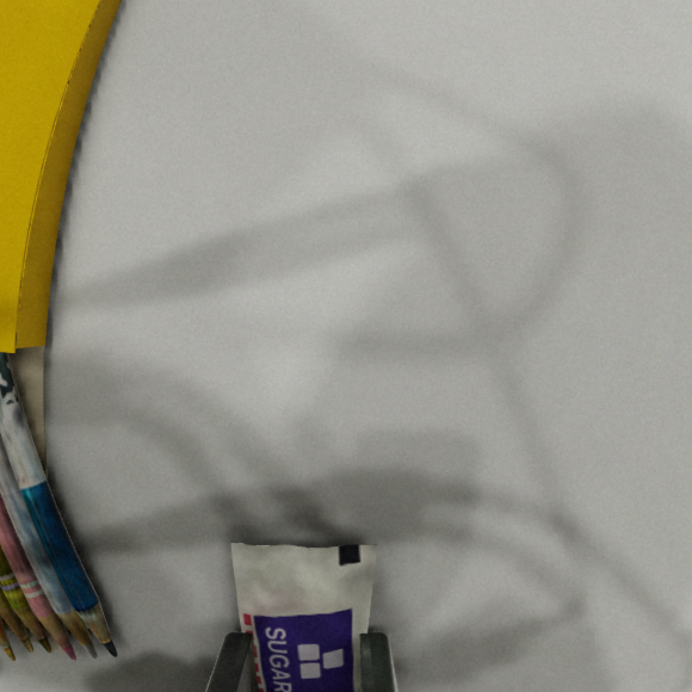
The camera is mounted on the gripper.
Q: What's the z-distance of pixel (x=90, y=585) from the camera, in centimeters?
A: Around 8.5 cm
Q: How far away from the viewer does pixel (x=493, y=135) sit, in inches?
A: Around 3.5 in
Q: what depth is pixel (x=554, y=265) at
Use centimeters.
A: Around 9.0 cm
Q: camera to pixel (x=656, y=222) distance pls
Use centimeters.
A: Around 9.0 cm
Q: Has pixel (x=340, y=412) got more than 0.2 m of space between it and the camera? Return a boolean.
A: False
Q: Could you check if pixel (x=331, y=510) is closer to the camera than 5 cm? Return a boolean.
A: False
